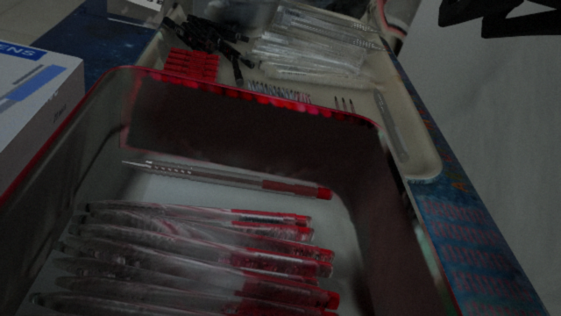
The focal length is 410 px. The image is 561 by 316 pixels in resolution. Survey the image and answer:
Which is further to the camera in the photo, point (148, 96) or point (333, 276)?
point (148, 96)

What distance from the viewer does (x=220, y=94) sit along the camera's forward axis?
25.5 cm

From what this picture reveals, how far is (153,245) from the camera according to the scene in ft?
0.66

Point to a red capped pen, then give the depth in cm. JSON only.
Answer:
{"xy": [184, 169], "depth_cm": 25.9}

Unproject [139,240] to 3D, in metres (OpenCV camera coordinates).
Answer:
(-0.068, 0.040, 0.199)

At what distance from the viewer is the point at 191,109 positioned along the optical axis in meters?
0.26

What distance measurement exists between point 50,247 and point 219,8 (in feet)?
1.10

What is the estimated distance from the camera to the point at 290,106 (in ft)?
0.85

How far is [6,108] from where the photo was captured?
171 mm

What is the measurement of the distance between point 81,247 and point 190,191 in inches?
3.11

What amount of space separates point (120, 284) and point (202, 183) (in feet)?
0.31

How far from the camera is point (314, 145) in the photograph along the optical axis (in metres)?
0.28

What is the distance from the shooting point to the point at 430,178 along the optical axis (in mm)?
313

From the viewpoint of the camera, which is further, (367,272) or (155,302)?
(367,272)

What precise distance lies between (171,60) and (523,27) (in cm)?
27.9

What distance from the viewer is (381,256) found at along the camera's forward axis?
0.23m

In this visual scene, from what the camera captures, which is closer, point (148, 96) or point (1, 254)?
point (1, 254)

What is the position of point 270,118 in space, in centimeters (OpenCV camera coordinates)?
(-0.6, -2.5, 26.6)

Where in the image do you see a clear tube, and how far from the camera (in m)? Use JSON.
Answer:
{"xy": [400, 153], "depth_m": 0.345}

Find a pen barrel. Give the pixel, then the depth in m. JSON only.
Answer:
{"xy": [335, 66], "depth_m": 0.459}
